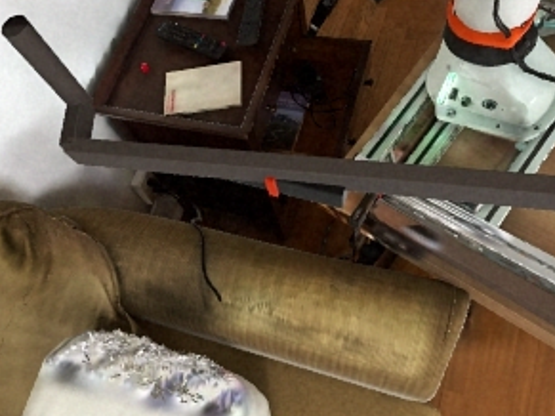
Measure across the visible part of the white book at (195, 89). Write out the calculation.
Actual size ≈ 18.6 cm
Endpoints: (165, 94), (241, 83)
Size in the image = √((241 − 165)² + (94 − 83)²) = 77 px
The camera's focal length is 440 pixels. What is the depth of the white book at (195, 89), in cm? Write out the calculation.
Distance = focal length × actual size ÷ size in the image = 440 × 18.6 ÷ 77 = 106.3 cm
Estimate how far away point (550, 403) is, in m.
1.24
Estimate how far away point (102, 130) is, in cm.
118.9
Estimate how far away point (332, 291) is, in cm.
74.3
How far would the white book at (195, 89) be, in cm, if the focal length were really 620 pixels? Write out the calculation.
Distance = focal length × actual size ÷ size in the image = 620 × 18.6 ÷ 77 = 149.8 cm
